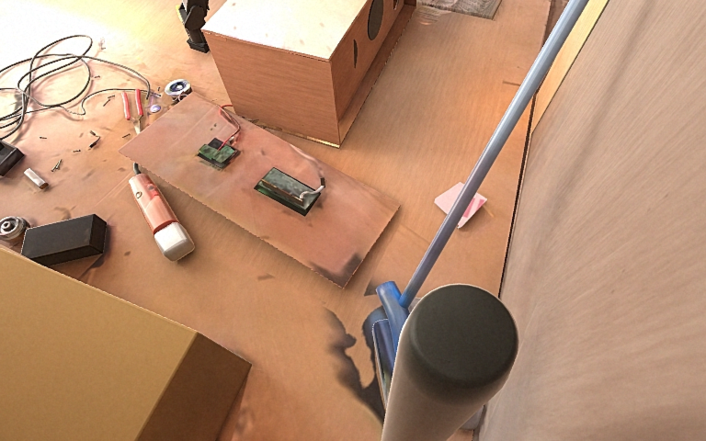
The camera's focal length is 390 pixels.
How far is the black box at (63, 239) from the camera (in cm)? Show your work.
True span ≈ 9.2 cm
Edge pixels: (59, 221), (69, 261)
Span in pixels = √((69 − 59)² + (261 − 221)²) = 41 px
Depth = focal length × true span ÷ span in pixels = 390 × 9.2 ÷ 41 = 87.5 cm
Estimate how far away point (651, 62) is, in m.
0.450
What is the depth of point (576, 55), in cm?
79.2
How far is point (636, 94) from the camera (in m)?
0.462
